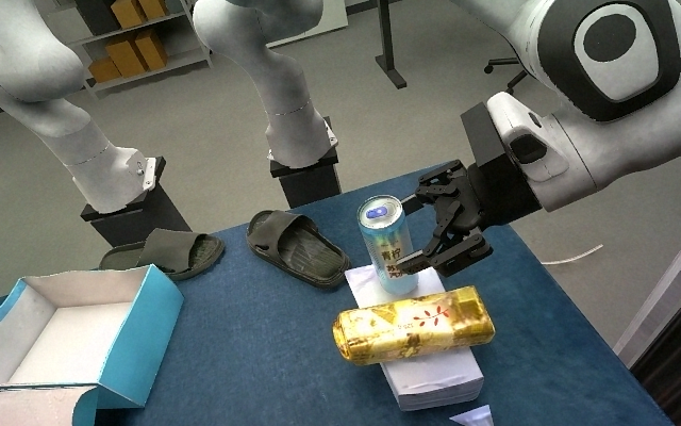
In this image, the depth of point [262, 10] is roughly sixty-four centimetres.
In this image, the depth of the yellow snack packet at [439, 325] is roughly forty-two centimetres.
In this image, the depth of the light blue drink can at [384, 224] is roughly forty-two centimetres.
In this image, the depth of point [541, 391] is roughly forty-seven centimetres.
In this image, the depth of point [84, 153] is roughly eighty-four centimetres.
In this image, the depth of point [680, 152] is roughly thirty-one centimetres.
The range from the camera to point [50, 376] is sixty-three centimetres.
